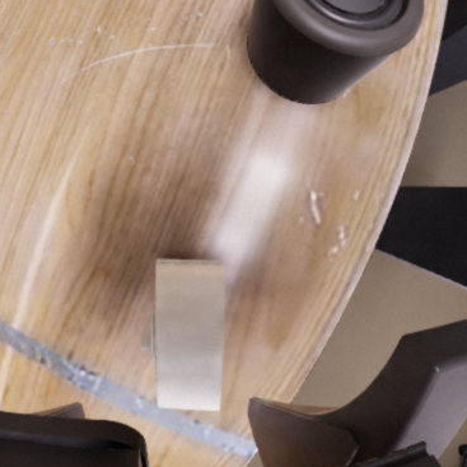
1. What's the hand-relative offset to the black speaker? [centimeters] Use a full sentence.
The end effector reaches the black speaker with its fingertips after moving 6cm right, 17cm up and 4cm forward.
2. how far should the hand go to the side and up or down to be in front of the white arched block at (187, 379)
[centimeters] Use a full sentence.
To face the white arched block at (187, 379) head-on, the hand should translate 1cm right and 0cm up.
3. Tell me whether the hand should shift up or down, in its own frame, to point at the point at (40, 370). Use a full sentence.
To aim directly at the point at (40, 370), the end effector must shift, in its own frame, down.
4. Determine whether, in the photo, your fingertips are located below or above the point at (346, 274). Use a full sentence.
The fingertips appear below the point at (346, 274) in the photo.
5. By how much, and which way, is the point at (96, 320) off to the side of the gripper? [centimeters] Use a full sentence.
The off-center distance of the point at (96, 320) from the gripper centerline is 5cm left.
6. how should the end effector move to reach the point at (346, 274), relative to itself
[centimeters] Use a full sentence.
For the jaws to reach the point at (346, 274), they need to travel 13cm right, 1cm up and 9cm forward.
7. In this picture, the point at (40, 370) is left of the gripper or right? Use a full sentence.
For alignment with the point at (40, 370), the direction of travel is left.
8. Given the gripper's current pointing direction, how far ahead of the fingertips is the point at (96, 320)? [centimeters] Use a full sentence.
The forward distance from the fingertips along the approach axis to the point at (96, 320) is 11cm.
